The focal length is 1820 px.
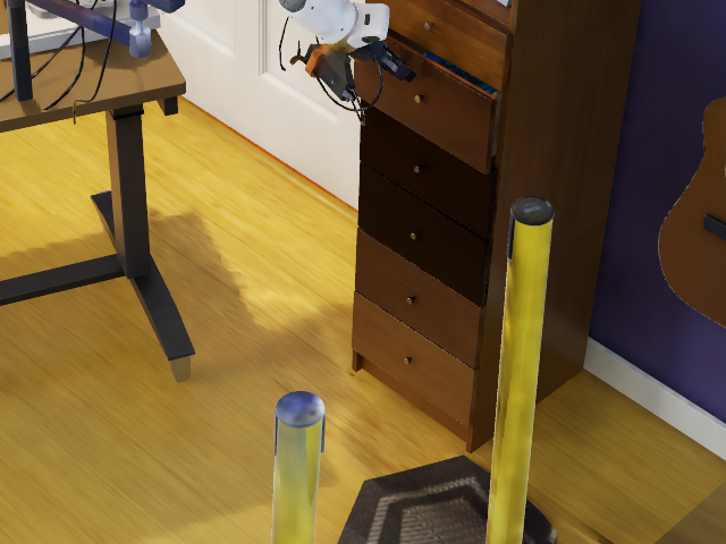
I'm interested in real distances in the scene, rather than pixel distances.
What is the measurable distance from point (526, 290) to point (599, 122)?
27.20 inches

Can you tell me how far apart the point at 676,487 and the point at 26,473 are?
1.397 m

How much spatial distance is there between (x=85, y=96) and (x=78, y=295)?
93.6 centimetres

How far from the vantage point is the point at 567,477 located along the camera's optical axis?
3.931 meters

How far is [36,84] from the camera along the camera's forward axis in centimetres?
351.9

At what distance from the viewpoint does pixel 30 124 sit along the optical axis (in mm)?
3457

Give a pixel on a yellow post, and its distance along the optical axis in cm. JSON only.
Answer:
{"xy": [526, 323], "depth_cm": 312.8}

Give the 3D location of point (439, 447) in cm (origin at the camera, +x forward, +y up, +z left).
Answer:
(399.0, -38.5, -16.8)

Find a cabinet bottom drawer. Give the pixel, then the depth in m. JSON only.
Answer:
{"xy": [401, 350], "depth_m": 3.954}

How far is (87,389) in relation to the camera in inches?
161.19

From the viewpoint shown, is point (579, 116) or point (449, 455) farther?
point (449, 455)

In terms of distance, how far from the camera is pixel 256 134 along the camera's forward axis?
475.1 centimetres

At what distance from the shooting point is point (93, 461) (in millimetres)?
3929

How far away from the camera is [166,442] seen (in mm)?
3977

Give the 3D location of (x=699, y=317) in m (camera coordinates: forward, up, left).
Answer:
(3.867, -0.098, -0.717)

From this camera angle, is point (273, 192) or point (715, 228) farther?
point (273, 192)

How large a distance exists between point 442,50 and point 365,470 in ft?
3.308

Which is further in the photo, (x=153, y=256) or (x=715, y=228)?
(x=153, y=256)

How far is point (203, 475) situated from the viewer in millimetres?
3908
